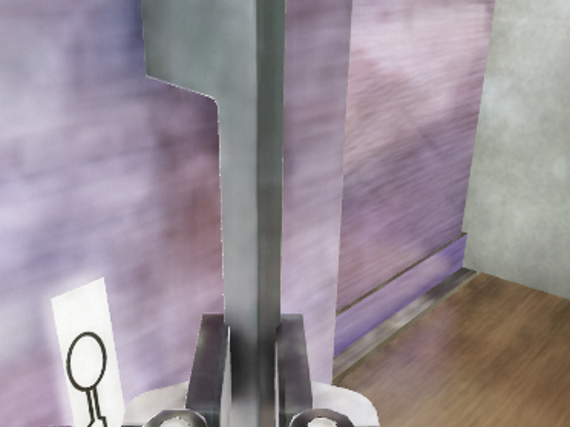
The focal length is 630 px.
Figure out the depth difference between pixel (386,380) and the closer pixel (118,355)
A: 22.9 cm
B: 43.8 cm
B
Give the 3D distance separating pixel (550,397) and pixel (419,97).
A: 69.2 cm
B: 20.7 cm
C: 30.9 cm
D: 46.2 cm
C
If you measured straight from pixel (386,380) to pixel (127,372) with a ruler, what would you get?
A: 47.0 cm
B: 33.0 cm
A
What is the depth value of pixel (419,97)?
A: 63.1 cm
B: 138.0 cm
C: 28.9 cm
A
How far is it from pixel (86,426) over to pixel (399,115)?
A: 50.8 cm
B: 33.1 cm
A
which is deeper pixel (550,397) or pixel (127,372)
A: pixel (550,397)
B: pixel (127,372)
A
